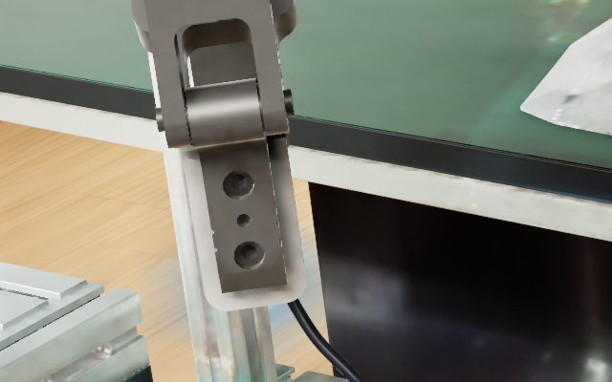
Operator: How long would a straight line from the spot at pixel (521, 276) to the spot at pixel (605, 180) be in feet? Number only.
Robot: 2
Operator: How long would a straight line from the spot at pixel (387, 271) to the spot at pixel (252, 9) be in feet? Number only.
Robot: 6
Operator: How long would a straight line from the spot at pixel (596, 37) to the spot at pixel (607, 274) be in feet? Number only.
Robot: 1
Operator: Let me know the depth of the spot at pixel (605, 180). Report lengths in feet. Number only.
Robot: 5
